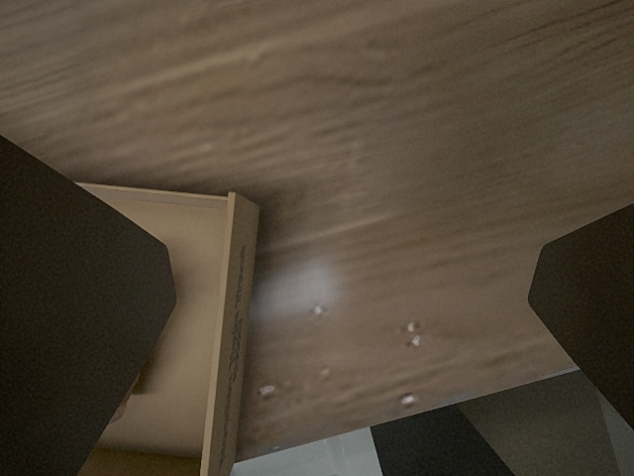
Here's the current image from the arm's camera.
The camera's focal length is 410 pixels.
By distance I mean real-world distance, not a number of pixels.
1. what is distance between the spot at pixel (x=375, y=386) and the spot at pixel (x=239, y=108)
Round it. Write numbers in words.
seven inches
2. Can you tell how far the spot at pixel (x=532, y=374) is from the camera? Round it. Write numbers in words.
nine inches
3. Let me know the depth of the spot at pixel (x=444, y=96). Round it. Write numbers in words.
nine inches
